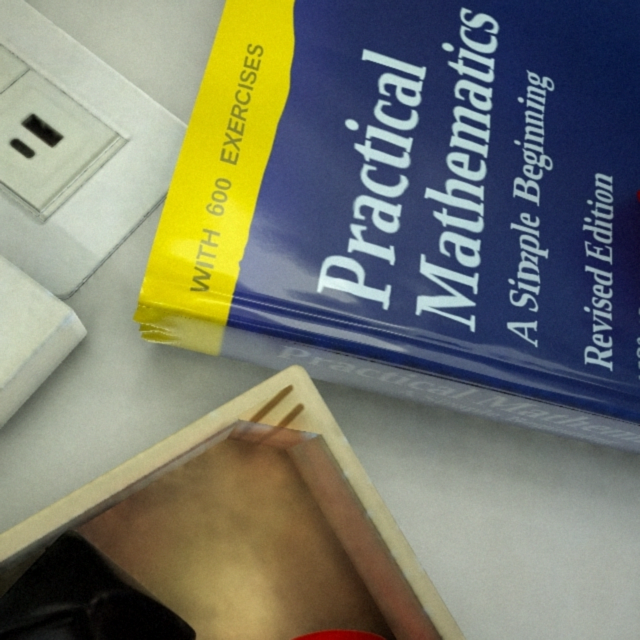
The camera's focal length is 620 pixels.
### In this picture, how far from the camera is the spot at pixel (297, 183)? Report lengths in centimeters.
Estimated at 17.4 cm.

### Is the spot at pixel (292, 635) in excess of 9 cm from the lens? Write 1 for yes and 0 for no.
1

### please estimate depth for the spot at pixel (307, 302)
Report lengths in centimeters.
16.4 cm, roughly.

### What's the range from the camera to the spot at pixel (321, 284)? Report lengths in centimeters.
Maybe 16.6 cm.

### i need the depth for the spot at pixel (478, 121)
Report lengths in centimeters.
19.3 cm, roughly.

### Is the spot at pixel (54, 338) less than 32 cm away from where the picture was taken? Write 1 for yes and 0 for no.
1

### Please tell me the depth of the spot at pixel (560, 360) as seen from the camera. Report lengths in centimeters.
Around 17.6 cm.

